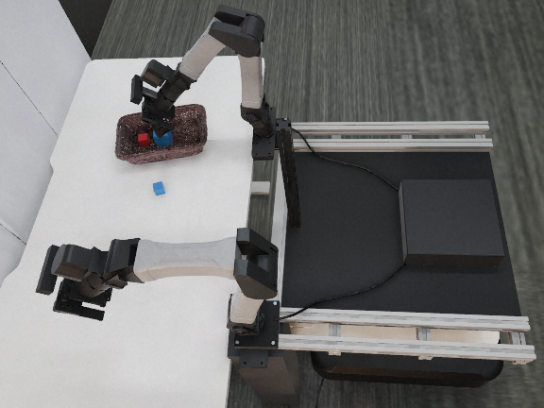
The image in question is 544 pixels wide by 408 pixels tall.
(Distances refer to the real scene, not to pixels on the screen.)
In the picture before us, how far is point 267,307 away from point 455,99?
186.6 centimetres

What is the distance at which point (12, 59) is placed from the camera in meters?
1.43

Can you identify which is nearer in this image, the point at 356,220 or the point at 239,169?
the point at 356,220

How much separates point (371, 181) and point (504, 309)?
490 millimetres

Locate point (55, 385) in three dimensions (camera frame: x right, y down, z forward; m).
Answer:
(-0.554, 0.465, 1.216)

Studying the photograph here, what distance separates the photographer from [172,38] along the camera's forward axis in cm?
302.6

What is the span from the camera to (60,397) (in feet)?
3.94

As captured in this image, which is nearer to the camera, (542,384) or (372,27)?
(542,384)

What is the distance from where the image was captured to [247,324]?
1.07 m

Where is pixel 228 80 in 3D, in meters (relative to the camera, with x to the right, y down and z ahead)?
(-0.159, -0.448, 1.719)

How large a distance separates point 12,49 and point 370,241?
3.938 ft

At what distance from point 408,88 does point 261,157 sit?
1498 mm

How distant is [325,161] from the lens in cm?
145.0

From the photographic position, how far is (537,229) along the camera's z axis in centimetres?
210.0

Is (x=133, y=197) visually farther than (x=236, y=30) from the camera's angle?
Yes

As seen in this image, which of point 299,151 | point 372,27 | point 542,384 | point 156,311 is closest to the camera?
point 156,311

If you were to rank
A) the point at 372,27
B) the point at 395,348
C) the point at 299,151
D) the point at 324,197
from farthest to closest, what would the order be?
the point at 372,27 → the point at 299,151 → the point at 324,197 → the point at 395,348

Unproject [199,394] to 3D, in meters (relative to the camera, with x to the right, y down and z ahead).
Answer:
(-0.178, 0.469, 1.168)

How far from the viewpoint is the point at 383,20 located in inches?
114.65

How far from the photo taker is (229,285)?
1308mm

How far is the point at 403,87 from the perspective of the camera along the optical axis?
2.61m

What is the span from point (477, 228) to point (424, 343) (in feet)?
1.08

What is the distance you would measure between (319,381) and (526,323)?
37.31 inches
